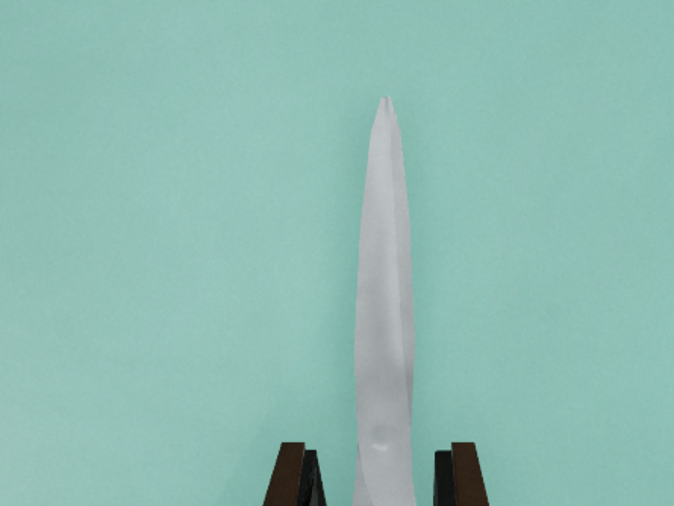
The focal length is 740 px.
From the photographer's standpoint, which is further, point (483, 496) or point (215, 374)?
point (215, 374)

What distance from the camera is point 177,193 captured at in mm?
147

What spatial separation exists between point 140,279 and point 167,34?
4.8cm

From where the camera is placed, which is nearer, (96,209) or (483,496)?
(483,496)

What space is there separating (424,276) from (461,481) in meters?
0.042

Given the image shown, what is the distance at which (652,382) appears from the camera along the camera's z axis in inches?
5.87

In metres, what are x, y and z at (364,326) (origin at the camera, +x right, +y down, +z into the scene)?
(0.005, 0.014, 0.145)

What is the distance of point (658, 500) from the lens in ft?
0.512

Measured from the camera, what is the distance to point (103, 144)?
0.146m

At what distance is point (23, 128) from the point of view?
14.7 centimetres

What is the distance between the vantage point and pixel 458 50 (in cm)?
13.6

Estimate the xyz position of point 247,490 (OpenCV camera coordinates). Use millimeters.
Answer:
(-20, 52, 164)

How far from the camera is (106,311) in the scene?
0.509 feet

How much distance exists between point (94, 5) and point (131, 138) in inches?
0.95

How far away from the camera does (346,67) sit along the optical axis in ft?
0.453

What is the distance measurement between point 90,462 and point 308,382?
0.052m

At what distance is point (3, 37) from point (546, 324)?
0.116 meters

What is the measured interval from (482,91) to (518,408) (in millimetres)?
66

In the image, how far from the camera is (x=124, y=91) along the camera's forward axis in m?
0.143

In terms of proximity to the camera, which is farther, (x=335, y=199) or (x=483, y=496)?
(x=335, y=199)

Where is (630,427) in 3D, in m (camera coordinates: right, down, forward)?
(0.063, 0.037, 0.152)
